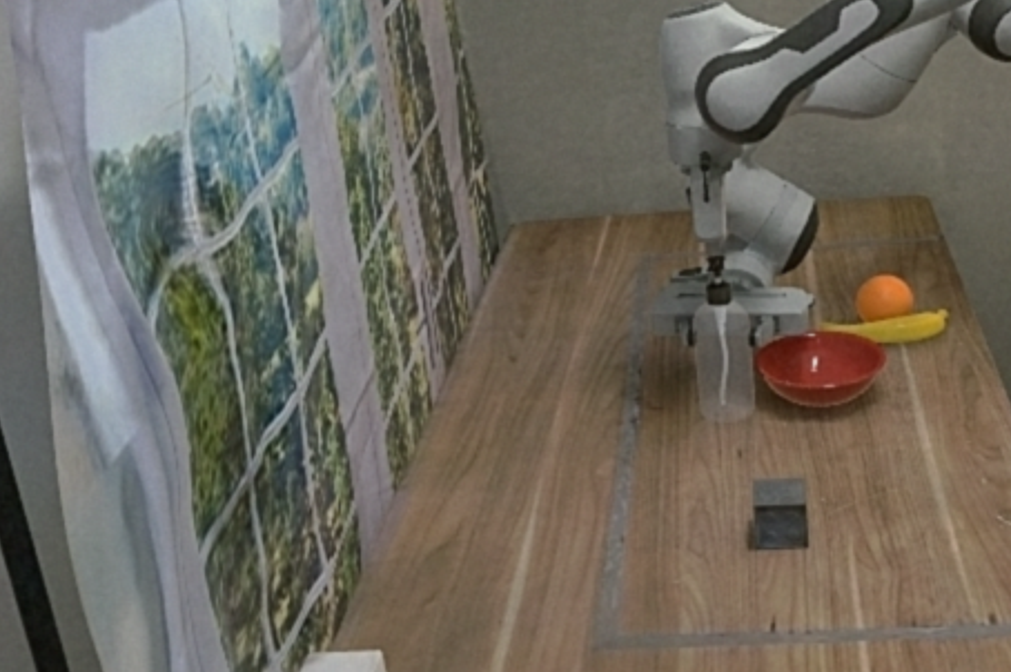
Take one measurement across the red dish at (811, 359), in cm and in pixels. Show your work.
Real size ≈ 15.5 cm
Opposite edges: (755, 369), (881, 369)
Size in the image = 881 - 755 = 126 px
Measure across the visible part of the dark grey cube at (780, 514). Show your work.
Real size ≈ 7.4 cm
Opposite edges: (780, 478), (780, 549)
Size in the image = 549 - 478 = 71 px
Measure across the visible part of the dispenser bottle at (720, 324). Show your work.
Real size ≈ 21.1 cm
Opposite edges: (716, 255), (728, 422)
Size in the image = √((728 - 716)² + (422 - 255)²) = 167 px
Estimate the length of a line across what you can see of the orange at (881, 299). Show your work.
Real size ≈ 7.4 cm
Opposite edges: (857, 299), (912, 299)
Size in the image = 912 - 857 = 55 px
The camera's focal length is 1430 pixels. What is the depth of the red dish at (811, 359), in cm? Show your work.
Depth = focal length × real size / size in the image = 1430 × 15.5 / 126 = 175.9 cm
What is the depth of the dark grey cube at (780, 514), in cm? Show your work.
Depth = focal length × real size / size in the image = 1430 × 7.4 / 71 = 149.0 cm
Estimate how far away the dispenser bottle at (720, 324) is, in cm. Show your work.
Depth = focal length × real size / size in the image = 1430 × 21.1 / 167 = 180.7 cm
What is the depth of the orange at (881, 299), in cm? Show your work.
Depth = focal length × real size / size in the image = 1430 × 7.4 / 55 = 192.4 cm
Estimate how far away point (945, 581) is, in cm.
141.6
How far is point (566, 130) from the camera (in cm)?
251.2
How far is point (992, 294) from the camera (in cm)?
256.8
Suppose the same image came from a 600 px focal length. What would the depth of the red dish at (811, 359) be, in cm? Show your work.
Depth = focal length × real size / size in the image = 600 × 15.5 / 126 = 73.8 cm
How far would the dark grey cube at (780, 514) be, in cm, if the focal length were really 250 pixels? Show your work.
Depth = focal length × real size / size in the image = 250 × 7.4 / 71 = 26.1 cm
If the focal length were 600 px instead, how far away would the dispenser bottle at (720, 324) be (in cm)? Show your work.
Depth = focal length × real size / size in the image = 600 × 21.1 / 167 = 75.8 cm
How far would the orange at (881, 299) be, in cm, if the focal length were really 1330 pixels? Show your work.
Depth = focal length × real size / size in the image = 1330 × 7.4 / 55 = 178.9 cm
